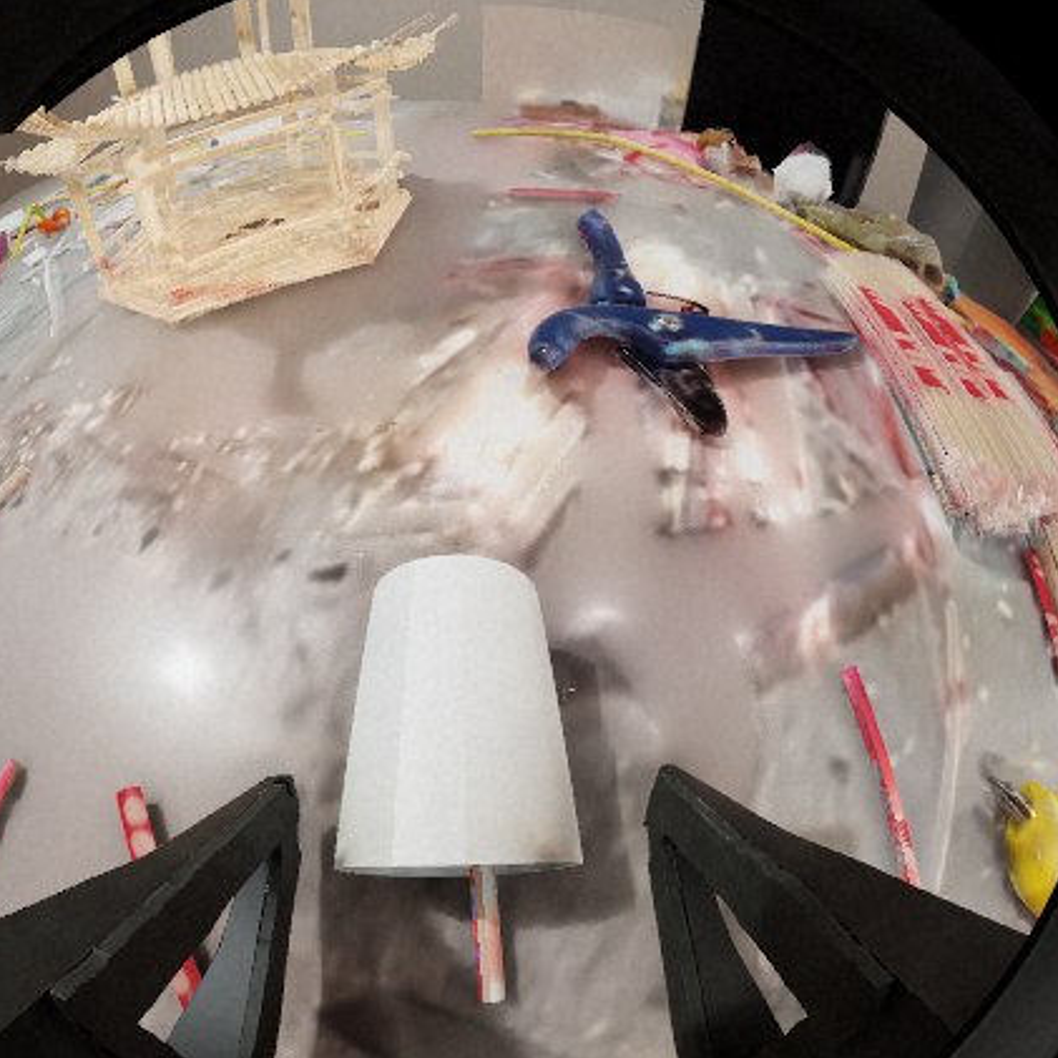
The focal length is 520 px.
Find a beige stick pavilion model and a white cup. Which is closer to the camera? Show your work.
Beige stick pavilion model: pixel (167, 265), depth ≈ 17.8 cm
White cup: pixel (410, 797), depth ≈ 7.4 cm
Depths: 7.4 < 17.8
Closer to the camera: white cup
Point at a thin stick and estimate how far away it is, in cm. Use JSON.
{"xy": [491, 993], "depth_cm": 8.2}
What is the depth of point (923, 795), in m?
0.100
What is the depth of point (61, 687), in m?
0.119
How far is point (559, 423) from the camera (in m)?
0.162
